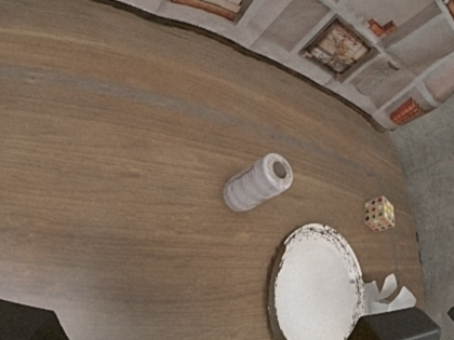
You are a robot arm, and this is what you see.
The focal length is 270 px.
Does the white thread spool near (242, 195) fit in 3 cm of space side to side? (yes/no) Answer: no
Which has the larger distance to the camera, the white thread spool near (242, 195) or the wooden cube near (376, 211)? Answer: I think the wooden cube.
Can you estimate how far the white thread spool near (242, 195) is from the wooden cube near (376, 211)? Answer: Just about 389 mm.
